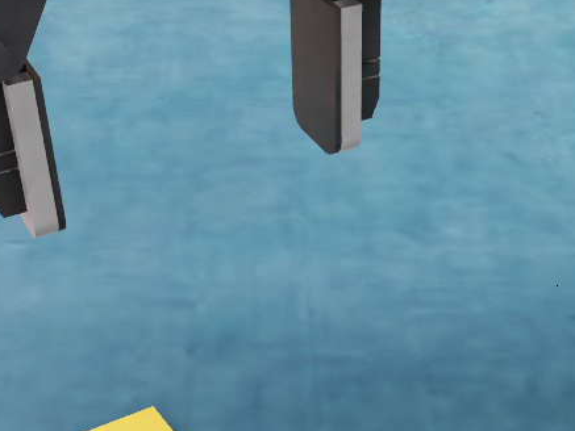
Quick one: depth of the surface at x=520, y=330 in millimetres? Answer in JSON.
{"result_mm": 395}
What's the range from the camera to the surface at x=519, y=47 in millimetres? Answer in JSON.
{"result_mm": 564}
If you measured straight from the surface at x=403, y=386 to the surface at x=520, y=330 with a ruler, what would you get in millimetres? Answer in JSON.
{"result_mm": 48}
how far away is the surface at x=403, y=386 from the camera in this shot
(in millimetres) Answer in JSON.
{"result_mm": 375}
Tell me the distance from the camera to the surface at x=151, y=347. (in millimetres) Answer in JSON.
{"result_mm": 395}
